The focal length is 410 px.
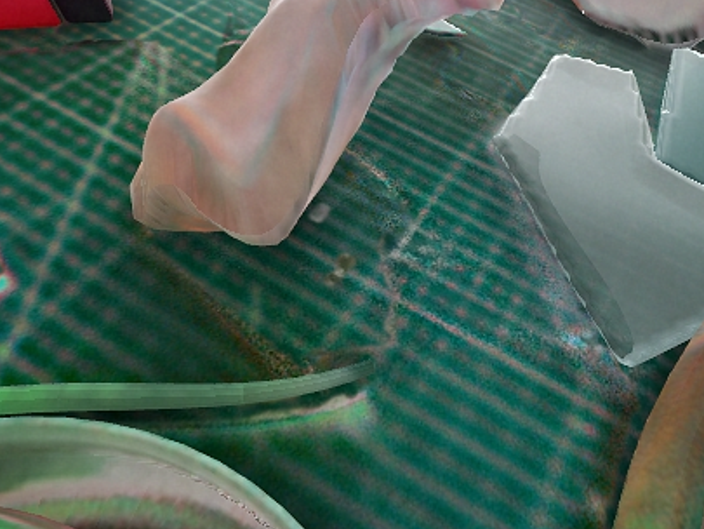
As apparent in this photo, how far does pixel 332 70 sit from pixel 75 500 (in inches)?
3.19

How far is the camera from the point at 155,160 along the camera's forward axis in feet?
0.248

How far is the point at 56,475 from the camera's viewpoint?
7.1 cm

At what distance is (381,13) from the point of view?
0.218 feet

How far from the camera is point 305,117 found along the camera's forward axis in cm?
7.1

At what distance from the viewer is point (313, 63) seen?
0.071m

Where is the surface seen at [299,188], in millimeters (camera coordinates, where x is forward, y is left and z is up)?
(69, 7, 12)

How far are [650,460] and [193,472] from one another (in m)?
0.079

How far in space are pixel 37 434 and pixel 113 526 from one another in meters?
0.019

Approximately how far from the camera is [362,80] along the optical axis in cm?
8.0

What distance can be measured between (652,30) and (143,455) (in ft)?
0.659

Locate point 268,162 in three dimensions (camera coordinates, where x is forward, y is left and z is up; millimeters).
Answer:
(71, 12, 16)

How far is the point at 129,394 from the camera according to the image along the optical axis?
0.076 m

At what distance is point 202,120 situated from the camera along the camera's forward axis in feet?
0.250

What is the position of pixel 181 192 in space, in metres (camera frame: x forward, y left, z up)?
(0.072, 0.027, 0.011)

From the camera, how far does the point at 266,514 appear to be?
5.9cm
